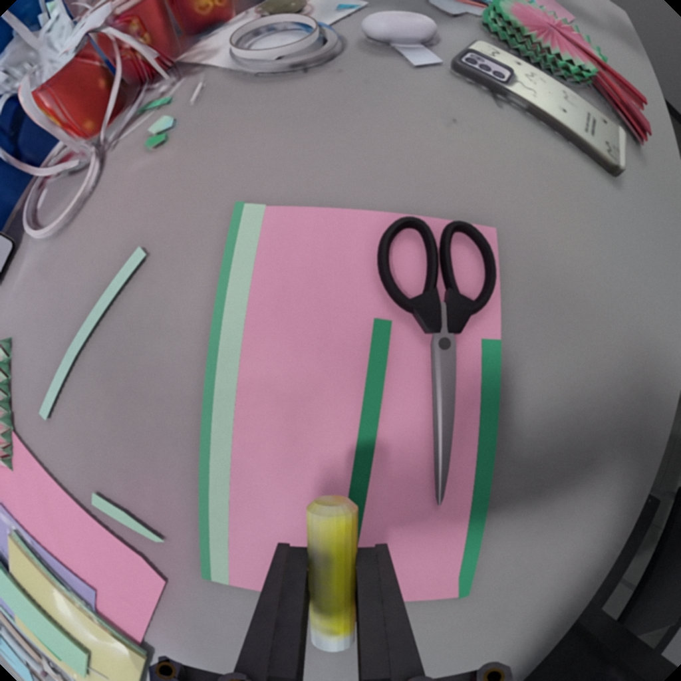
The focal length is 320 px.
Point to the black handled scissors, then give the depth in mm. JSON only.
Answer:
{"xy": [440, 324], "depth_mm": 146}

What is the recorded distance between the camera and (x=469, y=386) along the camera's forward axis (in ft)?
0.489

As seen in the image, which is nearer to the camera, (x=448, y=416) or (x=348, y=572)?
(x=348, y=572)

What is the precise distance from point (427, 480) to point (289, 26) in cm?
36.3

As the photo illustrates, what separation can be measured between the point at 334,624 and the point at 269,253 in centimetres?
17.2

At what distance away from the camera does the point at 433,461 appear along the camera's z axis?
0.144 metres

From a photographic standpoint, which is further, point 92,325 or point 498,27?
point 498,27

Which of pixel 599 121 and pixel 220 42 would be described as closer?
pixel 599 121

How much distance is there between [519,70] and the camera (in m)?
0.178

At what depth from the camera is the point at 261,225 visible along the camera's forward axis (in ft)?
0.530

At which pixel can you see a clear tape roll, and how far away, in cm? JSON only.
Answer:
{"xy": [328, 50], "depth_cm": 17.5}

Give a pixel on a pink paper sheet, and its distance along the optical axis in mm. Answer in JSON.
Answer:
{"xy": [132, 606], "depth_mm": 129}

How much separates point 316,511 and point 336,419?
0.051m

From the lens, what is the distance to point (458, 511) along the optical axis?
14.0 cm

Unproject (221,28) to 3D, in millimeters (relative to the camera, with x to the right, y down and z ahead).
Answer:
(-117, -309, 198)

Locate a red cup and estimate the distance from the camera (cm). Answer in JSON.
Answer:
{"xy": [89, 88], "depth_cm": 14.1}

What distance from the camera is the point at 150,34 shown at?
5.78 inches

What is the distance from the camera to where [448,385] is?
0.471ft

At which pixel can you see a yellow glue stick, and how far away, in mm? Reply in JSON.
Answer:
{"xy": [332, 580], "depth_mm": 95}

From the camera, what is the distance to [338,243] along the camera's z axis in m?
0.160

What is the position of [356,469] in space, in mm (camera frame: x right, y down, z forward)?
(7, 60, 142)

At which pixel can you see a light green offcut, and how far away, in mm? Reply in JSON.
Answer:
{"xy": [120, 517], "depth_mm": 139}

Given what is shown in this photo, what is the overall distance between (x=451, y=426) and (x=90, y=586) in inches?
10.28
